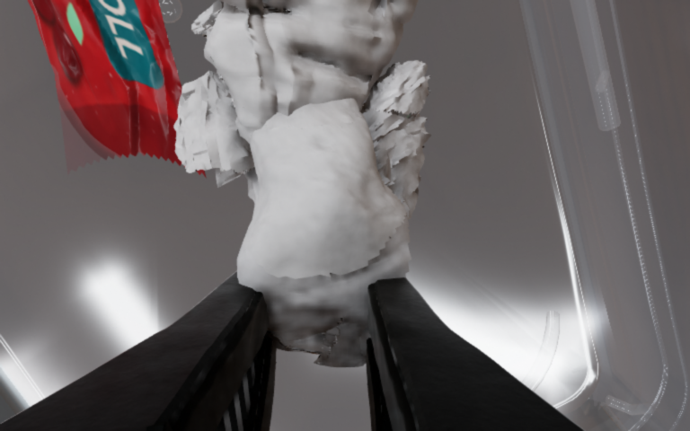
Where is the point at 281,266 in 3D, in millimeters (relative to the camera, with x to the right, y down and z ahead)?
(-9, 7, 81)

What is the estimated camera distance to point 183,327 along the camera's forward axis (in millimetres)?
70

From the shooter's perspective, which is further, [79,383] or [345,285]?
[345,285]

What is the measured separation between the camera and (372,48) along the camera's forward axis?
8.4 cm

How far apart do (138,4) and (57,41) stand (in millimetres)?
22

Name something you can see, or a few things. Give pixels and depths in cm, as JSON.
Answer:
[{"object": "crumpled white napkin", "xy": [320, 164], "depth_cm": 7.6}]

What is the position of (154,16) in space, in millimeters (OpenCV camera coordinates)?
(-38, -40, 110)

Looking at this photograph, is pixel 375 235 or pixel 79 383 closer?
pixel 79 383

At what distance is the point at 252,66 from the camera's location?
75 millimetres

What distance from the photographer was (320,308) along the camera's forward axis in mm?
89

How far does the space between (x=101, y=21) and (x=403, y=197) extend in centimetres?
7.1

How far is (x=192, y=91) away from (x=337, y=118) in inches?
1.07

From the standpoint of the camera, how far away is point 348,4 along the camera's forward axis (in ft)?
0.256

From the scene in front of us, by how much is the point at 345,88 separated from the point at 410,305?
3.3cm

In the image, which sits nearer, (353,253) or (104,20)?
(353,253)

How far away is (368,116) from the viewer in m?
0.088

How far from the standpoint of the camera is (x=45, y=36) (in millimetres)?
116

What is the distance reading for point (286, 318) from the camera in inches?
3.61
